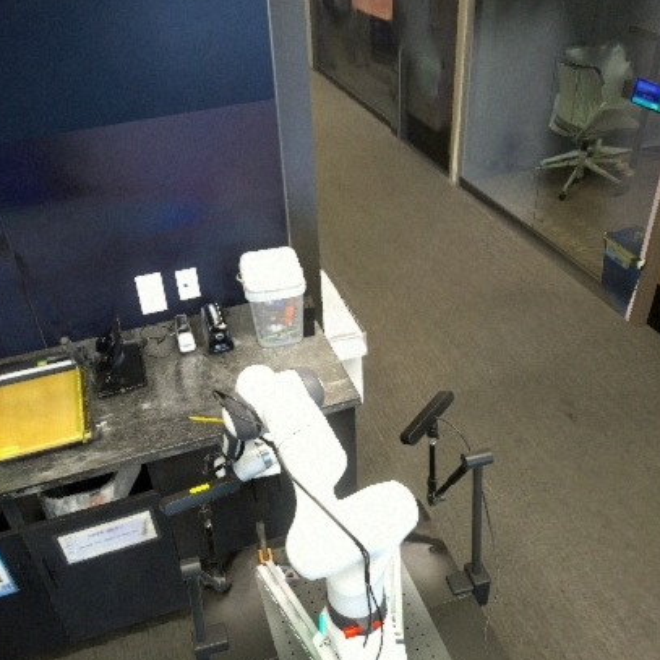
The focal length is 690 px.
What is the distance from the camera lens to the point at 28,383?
2.121m

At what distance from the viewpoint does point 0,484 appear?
6.101 ft

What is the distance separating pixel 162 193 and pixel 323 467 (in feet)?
4.176

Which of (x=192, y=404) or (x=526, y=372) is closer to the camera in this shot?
(x=192, y=404)

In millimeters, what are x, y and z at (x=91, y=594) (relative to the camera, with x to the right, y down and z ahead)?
(-763, 846, 2191)

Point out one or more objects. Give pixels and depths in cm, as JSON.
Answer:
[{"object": "cabinet door", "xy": [107, 581], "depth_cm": 218.3}]

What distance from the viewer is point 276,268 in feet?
7.364

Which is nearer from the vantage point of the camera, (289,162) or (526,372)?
(289,162)

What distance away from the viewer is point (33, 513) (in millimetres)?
2096

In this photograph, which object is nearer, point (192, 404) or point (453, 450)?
point (192, 404)

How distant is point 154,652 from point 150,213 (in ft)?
4.895

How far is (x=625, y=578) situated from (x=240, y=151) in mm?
2023

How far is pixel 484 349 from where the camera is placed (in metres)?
3.623

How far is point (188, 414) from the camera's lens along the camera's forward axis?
205.5 centimetres

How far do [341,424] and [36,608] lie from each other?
111.8cm

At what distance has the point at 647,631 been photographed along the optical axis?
2.366 meters

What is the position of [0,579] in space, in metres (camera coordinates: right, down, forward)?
(-0.976, 0.740, 2.021)

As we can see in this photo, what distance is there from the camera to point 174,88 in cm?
202.3
